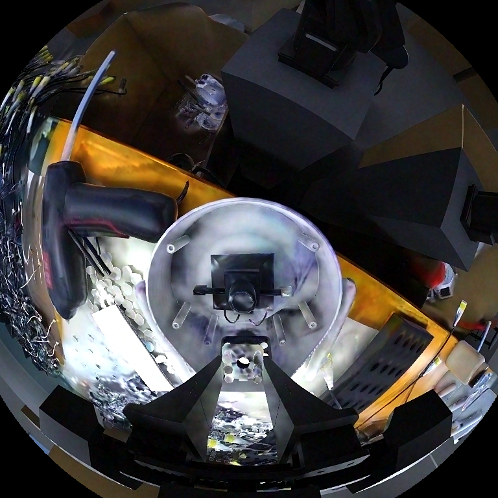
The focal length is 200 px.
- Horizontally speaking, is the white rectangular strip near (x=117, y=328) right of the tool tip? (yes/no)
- no
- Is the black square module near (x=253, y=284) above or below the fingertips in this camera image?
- The black square module near (x=253, y=284) appears above the fingertips in the camera image.
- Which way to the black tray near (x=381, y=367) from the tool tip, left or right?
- Going by the photo, right.
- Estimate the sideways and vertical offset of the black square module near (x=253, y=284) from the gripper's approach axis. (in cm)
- In the gripper's own frame, pointing the fingers straight at the black square module near (x=253, y=284) calls for a shift of 0.5 centimetres right and 5.6 centimetres up.
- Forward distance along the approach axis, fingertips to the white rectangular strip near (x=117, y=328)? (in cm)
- About 4.9 centimetres along the axis.
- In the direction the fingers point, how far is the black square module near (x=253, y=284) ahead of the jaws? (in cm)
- The black square module near (x=253, y=284) is 0.6 centimetres ahead.
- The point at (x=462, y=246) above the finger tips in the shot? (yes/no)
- Yes.
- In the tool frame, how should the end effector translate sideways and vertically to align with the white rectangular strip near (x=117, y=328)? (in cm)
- The alignment correction needed for the white rectangular strip near (x=117, y=328) in the gripper's frame is 14.5 centimetres left and 2.4 centimetres down.
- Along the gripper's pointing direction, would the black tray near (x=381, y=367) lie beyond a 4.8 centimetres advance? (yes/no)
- no
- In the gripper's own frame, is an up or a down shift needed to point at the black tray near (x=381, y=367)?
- For pointing at the black tray near (x=381, y=367), the required vertical shift in gripper coordinates is down.
